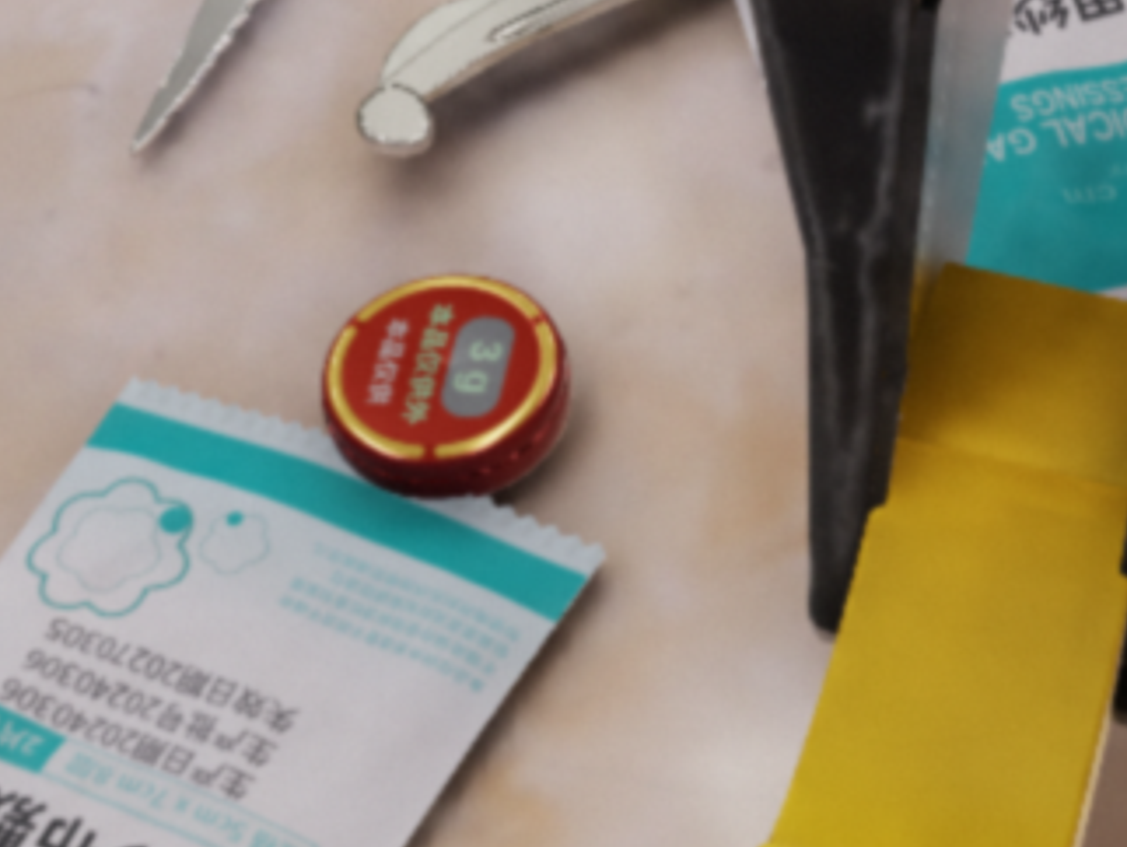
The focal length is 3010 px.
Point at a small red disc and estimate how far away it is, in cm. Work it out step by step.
Location: (407, 390)
Opposite edges: (322, 386), (573, 386)
Apparent span = 573 - 322 = 251 px
True span ≈ 2.7 cm
Distance = focal length * true span / apparent span = 3010 * 2.7 / 251 = 32.4 cm
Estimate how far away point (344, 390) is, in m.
0.324
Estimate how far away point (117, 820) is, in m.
0.296
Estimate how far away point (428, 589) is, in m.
0.312
